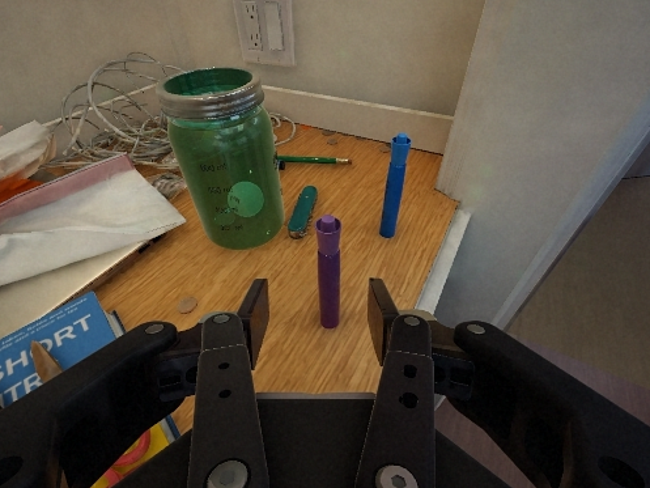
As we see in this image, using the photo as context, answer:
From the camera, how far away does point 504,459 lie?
81.2 cm

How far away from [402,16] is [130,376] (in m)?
0.498

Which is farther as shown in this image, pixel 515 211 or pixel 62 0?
pixel 62 0

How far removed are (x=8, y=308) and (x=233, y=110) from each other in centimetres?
27.2

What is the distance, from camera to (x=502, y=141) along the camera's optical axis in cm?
33.5

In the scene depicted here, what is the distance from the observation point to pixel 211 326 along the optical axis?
9.5 cm

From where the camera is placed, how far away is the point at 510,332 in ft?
3.511

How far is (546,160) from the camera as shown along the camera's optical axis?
326mm

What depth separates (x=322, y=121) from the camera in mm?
560

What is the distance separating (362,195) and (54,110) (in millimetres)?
513

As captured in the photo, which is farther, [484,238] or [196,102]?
[484,238]

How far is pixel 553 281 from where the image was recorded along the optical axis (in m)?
1.223

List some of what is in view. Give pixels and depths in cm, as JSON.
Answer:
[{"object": "teal pocket knife", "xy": [306, 202], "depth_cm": 38.5}, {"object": "white bag", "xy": [58, 221], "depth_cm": 31.6}, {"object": "green glass jar", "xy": [245, 196], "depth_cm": 29.1}, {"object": "purple marker", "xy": [331, 274], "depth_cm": 22.3}, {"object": "blue marker", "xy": [387, 223], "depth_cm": 34.2}, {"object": "tangled cables", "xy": [156, 145], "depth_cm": 47.6}]

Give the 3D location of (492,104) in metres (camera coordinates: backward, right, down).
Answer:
(-0.318, 0.172, -0.144)

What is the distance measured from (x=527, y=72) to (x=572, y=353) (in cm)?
108.3

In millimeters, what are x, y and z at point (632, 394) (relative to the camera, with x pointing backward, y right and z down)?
(-921, 908, 444)

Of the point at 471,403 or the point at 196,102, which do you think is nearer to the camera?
the point at 471,403

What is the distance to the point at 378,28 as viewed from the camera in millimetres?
436
